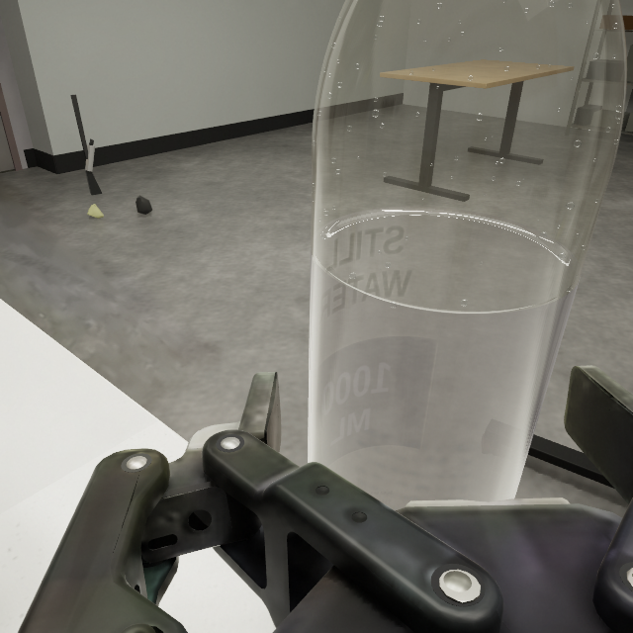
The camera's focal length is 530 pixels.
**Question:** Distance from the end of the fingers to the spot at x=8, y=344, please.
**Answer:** around 39.7 centimeters

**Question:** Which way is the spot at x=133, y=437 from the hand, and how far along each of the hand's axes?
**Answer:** left by 15.2 centimeters; down by 11.4 centimeters; forward by 15.3 centimeters

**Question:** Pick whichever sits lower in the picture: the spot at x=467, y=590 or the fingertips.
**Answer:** the spot at x=467, y=590

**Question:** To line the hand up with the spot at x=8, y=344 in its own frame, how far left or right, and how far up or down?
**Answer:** left by 28.7 centimeters; down by 9.0 centimeters

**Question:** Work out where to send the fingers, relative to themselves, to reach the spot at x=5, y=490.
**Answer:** left by 21.3 centimeters; down by 12.3 centimeters; forward by 10.9 centimeters

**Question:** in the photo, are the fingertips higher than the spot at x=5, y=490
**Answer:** yes

